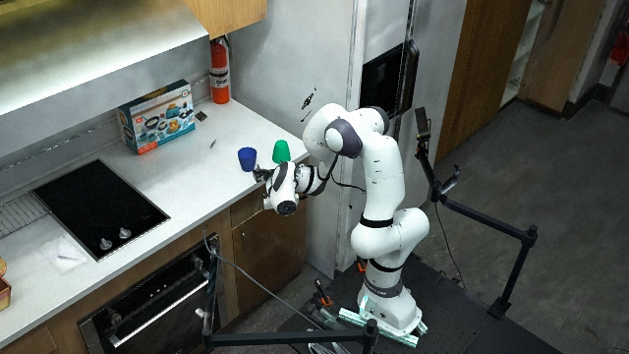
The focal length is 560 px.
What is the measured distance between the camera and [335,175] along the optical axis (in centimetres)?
252.4

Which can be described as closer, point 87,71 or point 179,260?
point 87,71

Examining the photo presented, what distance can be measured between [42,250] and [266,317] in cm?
119.6

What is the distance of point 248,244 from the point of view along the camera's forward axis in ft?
7.969

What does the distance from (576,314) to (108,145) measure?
7.932ft

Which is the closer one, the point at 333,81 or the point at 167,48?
the point at 167,48

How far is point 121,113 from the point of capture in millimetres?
2255

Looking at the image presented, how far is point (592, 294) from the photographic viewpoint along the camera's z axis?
9.739 ft

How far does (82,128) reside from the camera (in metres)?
2.267

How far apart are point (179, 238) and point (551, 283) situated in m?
2.042

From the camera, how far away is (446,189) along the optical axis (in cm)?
194.5

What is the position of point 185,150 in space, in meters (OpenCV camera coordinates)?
(-0.545, -0.110, 2.364)

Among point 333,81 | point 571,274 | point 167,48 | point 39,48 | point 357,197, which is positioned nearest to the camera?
point 39,48

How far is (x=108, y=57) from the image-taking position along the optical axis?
1.553 metres

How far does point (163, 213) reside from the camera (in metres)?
2.065

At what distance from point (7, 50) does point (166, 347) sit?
1.342 m

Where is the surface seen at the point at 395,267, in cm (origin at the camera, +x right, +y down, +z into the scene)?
(24.9, 27.9, 171.8)
